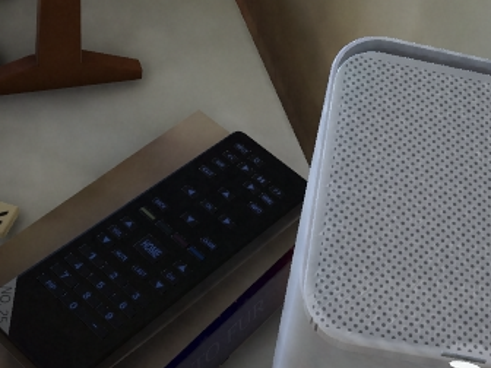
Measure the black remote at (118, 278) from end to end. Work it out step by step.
True span ≈ 15.9 cm
Endpoints: (14, 358), (276, 157)
Apparent span = √((276 - 14)² + (358 - 157)²) = 330 px
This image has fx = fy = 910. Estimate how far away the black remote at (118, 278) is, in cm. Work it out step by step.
Depth = focal length · true span / apparent span = 910 · 15.9 / 330 = 43.8 cm
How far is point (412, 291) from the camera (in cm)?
25.9
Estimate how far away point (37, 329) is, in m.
0.375
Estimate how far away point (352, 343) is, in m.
0.247
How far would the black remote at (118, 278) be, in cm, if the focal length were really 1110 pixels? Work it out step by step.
Depth = focal length · true span / apparent span = 1110 · 15.9 / 330 = 53.5 cm
